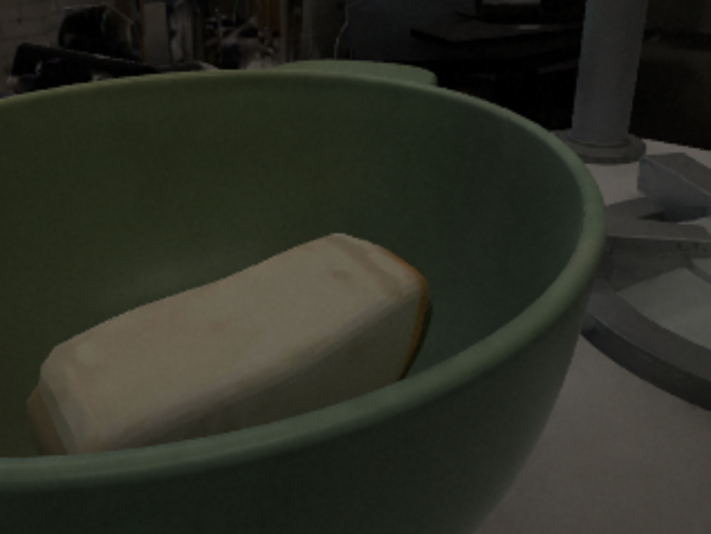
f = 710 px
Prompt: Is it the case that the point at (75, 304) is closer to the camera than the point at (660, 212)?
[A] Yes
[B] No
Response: A

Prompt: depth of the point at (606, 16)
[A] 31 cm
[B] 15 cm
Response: A

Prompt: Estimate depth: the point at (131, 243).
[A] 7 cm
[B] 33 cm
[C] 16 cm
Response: C

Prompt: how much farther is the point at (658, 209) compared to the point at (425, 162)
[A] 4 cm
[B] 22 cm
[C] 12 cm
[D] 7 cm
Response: C

